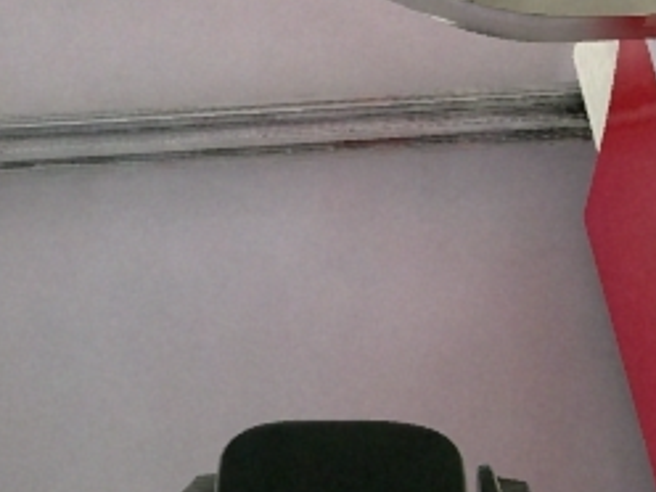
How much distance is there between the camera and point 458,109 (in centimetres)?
90.8

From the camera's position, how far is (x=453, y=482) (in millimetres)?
129

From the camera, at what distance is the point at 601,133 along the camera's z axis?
0.838 metres

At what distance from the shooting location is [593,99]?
0.849m

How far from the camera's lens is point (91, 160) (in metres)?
0.900

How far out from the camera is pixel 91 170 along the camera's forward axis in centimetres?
89.9

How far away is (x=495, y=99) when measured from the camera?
90.4cm

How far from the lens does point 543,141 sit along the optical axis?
2.996 ft
